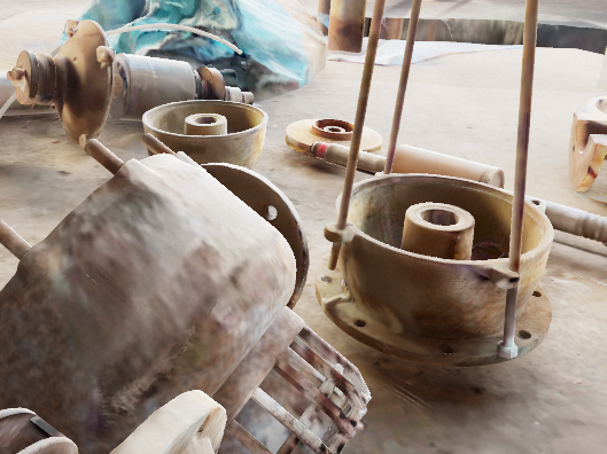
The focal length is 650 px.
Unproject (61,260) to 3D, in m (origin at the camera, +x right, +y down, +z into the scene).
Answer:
(-0.149, 0.021, 0.385)

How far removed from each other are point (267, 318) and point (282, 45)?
1.411 meters

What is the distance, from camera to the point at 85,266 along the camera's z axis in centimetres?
38.4

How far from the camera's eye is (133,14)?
172.8cm

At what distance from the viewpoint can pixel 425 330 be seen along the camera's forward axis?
67.1 centimetres

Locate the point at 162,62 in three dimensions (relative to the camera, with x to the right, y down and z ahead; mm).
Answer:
(-297, -347, 1321)

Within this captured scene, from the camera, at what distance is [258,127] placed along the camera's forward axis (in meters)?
1.091

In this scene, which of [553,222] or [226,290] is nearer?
[226,290]

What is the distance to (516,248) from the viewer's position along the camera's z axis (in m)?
0.610

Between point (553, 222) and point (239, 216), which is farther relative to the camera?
point (553, 222)

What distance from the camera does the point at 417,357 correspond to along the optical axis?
65.1 cm

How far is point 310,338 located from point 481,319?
0.240 meters

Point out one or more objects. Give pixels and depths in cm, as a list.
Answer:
- motor assembly (85,83): 117.0 cm
- long metal shaft (593,232): 94.6 cm
- round flanged housing (429,265): 62.3 cm

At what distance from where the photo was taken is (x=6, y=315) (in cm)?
38.5

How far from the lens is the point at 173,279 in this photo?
394mm

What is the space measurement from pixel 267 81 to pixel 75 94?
600 millimetres

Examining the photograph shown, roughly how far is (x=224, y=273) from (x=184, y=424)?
7.21 inches

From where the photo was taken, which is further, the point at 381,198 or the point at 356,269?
the point at 381,198
